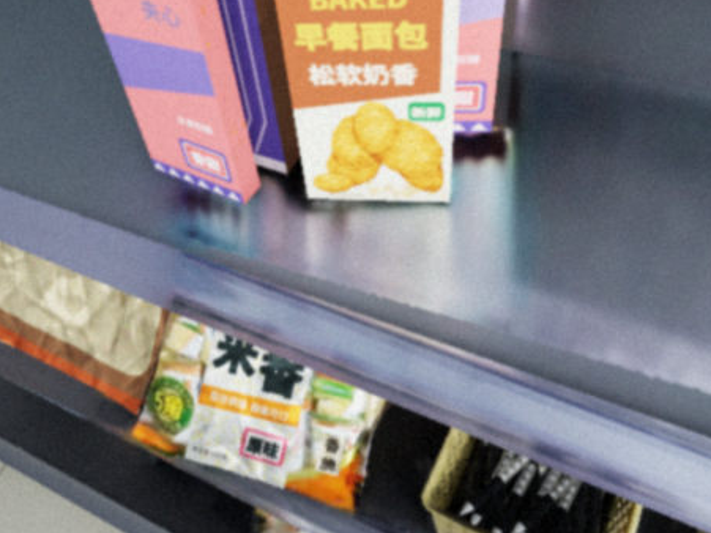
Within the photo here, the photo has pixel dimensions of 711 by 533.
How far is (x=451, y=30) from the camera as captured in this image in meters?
0.412

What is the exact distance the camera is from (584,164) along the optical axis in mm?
543

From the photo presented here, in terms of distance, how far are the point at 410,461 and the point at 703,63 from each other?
19.08 inches

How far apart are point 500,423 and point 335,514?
15.59 inches

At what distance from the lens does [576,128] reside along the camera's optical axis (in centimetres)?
56.7

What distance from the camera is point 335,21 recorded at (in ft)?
1.357

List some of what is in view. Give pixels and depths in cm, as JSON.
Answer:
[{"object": "baked bread box", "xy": [364, 119], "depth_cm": 47.1}, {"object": "black pen", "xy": [591, 518], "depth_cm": 70.8}]

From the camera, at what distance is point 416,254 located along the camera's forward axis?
0.501 meters

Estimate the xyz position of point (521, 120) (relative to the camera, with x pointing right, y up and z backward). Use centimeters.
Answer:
(13.0, 11.6, -57.7)

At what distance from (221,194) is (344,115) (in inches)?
5.14

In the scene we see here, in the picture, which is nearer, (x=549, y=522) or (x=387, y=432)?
(x=549, y=522)

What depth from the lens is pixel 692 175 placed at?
0.529 meters

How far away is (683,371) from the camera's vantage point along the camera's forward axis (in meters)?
0.436

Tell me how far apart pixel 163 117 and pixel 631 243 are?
13.23 inches

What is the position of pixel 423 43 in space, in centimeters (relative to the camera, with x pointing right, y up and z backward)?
(3.9, 13.1, -42.1)

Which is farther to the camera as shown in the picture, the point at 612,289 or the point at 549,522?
the point at 549,522

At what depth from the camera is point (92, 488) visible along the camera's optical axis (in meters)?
1.087
